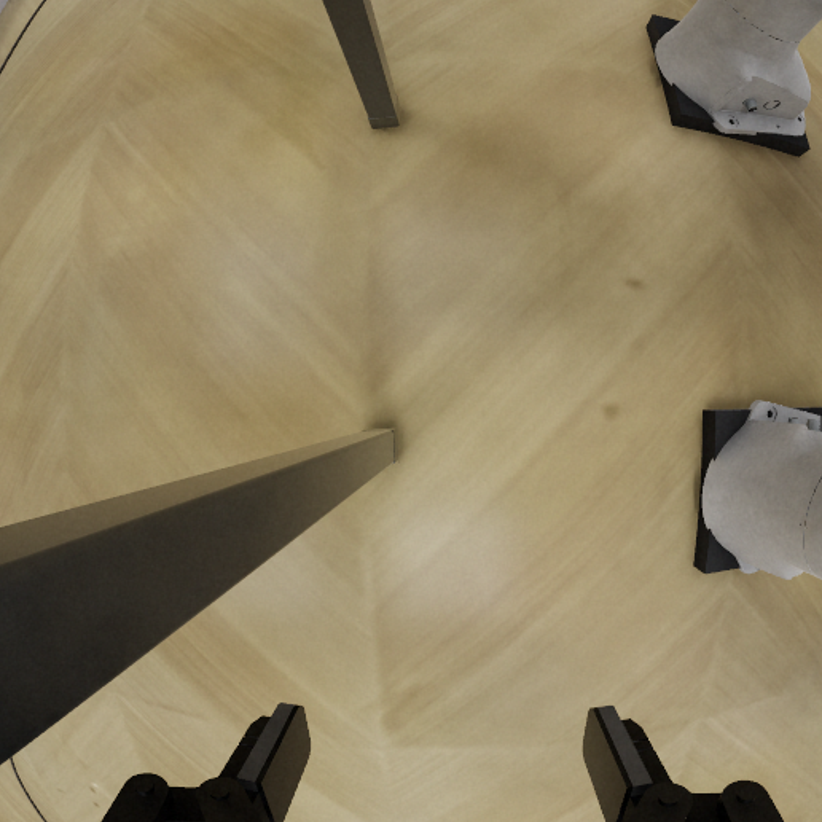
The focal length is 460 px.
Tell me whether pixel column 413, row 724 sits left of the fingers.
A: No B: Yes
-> B
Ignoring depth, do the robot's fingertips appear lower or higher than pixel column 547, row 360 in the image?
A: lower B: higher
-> A
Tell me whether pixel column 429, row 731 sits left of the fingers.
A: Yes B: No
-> A
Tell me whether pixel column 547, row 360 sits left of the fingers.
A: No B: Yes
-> A
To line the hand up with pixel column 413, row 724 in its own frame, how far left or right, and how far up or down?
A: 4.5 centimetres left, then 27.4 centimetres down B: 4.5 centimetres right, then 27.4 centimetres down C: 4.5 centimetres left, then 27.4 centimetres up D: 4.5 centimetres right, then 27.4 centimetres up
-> A
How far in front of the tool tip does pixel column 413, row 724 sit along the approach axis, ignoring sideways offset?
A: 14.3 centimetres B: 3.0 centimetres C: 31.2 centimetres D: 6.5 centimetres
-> C
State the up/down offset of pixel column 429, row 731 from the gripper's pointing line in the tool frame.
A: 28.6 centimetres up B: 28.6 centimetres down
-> B
